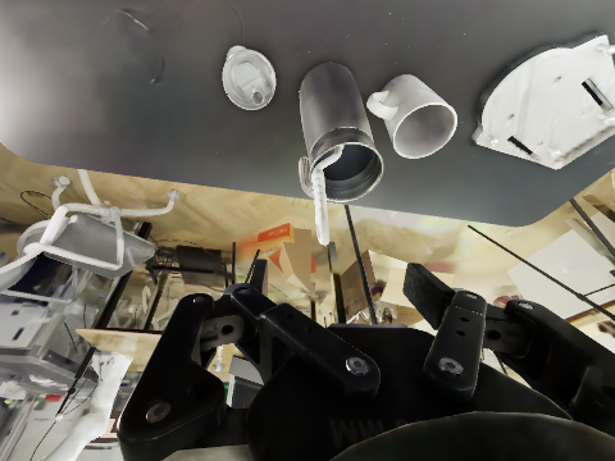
lens-to-bottle lid at column 245, row 78 distance: 405 mm
nearer to lens (the white mug at column 417, row 129 / the surface at column 454, row 187): the white mug at column 417, row 129
the surface at column 186, row 5 distance to camera: 338 mm
lens-to-metal mounting plate at column 566, row 127 distance: 509 mm
more remote of the surface at column 527, row 400 and the surface at column 182, row 74: the surface at column 182, row 74
the surface at column 595, row 48 depth value: 411 mm
distance the bottle lid at column 245, row 78 to the metal mounting plate at column 566, row 127: 583 mm
true distance the white mug at column 417, row 129 to the surface at column 406, row 119: 39 mm
